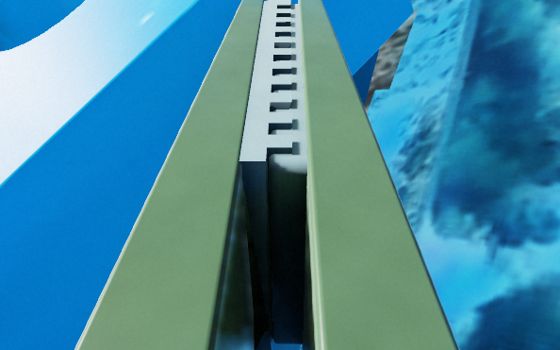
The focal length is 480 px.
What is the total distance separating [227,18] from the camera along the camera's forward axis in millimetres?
78

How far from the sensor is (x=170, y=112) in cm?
8.0

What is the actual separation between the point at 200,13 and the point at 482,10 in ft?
0.416

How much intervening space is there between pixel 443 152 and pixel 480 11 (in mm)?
63

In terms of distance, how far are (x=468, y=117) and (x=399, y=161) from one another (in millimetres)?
24

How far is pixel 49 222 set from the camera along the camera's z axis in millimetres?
75

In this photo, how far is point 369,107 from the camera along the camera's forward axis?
0.576 feet

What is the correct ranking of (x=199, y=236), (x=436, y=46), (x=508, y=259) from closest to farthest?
(x=199, y=236) → (x=508, y=259) → (x=436, y=46)

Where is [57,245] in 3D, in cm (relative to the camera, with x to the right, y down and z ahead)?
(-3.6, 1.1, 7.8)

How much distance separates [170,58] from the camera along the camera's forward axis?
75mm

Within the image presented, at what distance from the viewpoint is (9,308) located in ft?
0.255

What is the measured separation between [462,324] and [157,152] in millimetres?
73

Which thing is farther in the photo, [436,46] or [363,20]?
[436,46]

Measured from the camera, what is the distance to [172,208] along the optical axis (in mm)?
31

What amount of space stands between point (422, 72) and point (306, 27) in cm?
11.9

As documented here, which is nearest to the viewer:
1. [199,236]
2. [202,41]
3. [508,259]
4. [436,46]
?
[199,236]

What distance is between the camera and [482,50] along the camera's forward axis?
15.4 centimetres

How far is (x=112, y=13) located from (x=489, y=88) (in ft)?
0.354

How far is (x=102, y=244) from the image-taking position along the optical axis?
0.083 m

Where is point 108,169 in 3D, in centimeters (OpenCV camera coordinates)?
(-2.8, -0.1, 7.7)

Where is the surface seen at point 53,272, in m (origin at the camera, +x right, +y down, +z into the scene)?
(-0.038, 0.016, 0.080)

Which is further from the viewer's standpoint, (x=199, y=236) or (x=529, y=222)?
(x=529, y=222)

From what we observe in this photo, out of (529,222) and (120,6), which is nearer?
(120,6)
